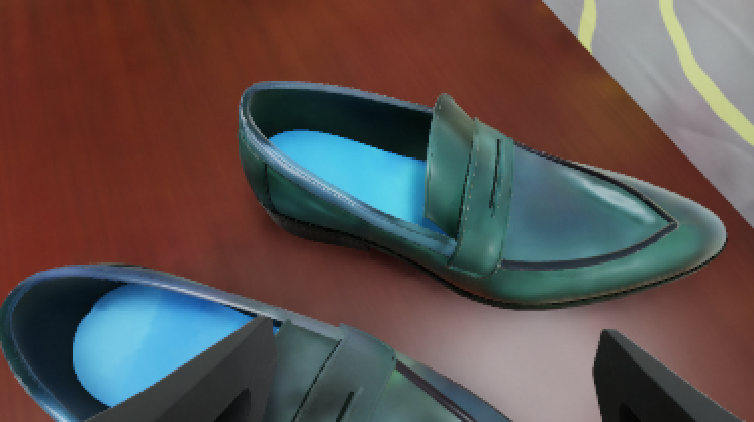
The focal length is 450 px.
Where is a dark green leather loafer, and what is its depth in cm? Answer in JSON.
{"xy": [637, 231], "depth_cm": 27.6}
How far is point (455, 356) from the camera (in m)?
0.283
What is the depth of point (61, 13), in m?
0.410
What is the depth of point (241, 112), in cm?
23.6
